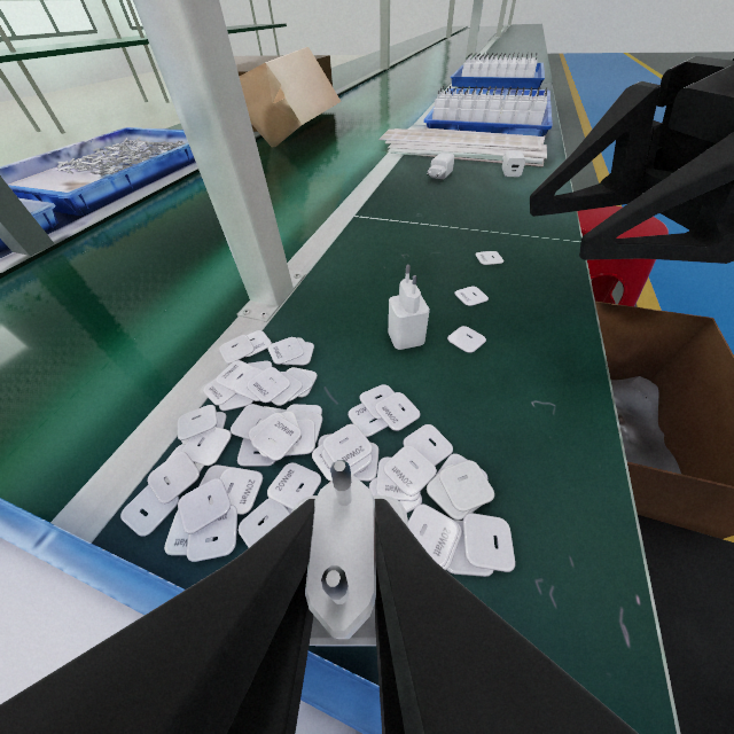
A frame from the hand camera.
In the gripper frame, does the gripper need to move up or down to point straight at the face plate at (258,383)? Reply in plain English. In the gripper's frame, pointing straight at the face plate at (258,383) requires the gripper to move down.
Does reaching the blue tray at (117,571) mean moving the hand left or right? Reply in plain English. In the photo, the blue tray at (117,571) is found to the left of the gripper.
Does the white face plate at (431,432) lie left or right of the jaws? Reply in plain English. Horizontally, the white face plate at (431,432) is offset from the gripper to the right.
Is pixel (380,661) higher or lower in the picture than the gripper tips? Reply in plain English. Pixel (380,661) is lower in the picture.
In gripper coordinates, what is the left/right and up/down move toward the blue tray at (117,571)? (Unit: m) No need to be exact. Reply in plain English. To center the blue tray at (117,571) on the tool axis, the gripper moves 0.13 m left and 0.10 m down.
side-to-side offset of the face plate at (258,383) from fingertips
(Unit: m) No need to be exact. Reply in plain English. The left/right displacement of the face plate at (258,383) relative to the tool tip is 0.09 m left.
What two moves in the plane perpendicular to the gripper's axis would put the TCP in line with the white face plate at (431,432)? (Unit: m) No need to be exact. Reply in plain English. In the gripper's own frame, pointing the fingers straight at the white face plate at (431,432) calls for a shift of 0.06 m right and 0.06 m down.
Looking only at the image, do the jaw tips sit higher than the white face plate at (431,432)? No.
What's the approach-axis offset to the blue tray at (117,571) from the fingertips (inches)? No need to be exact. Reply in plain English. The along-axis distance from the fingertips to the blue tray at (117,571) works out to 3 in.
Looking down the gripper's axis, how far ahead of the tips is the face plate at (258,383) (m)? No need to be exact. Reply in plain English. Ignoring sideways offset, the face plate at (258,383) is ahead of the fingertips along the gripper's pointing direction by 0.21 m.
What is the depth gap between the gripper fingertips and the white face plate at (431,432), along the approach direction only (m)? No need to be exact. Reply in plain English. The gripper's remaining advance to be level with the white face plate at (431,432) is 0.17 m.
